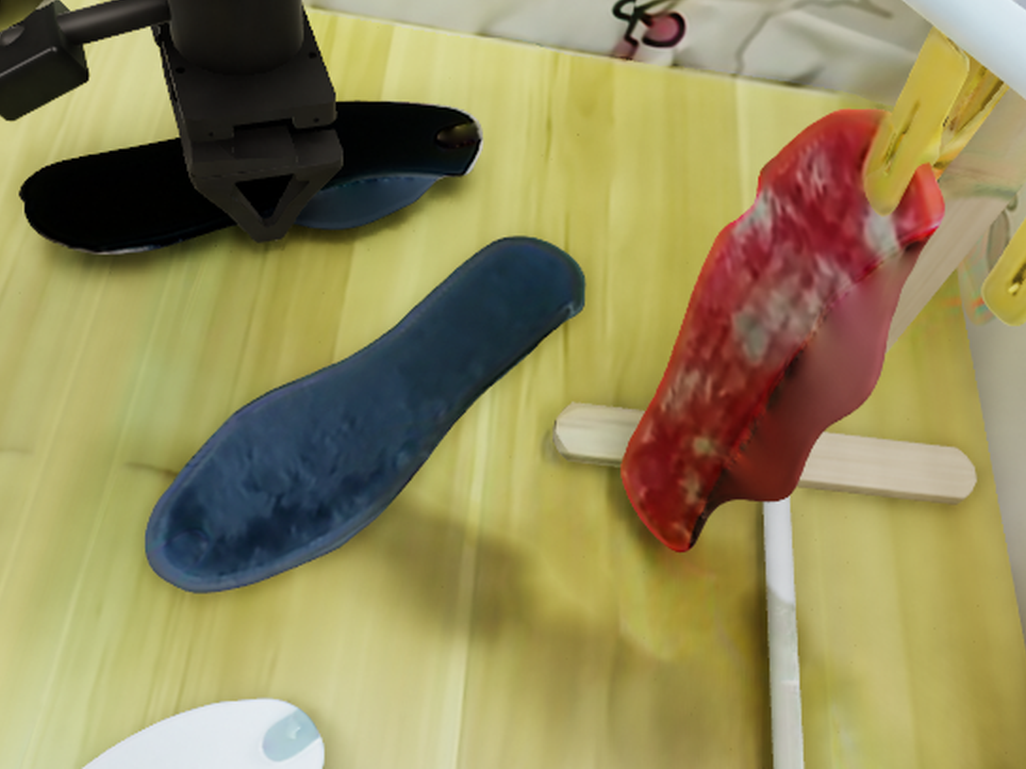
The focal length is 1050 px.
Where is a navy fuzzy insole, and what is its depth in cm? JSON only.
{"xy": [370, 447], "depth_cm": 50.0}
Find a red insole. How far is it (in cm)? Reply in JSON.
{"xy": [836, 285], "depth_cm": 33.4}
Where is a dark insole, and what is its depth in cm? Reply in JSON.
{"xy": [112, 210], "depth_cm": 51.8}
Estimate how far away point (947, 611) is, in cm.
50.8
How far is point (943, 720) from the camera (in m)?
0.48
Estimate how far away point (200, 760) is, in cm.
41.9
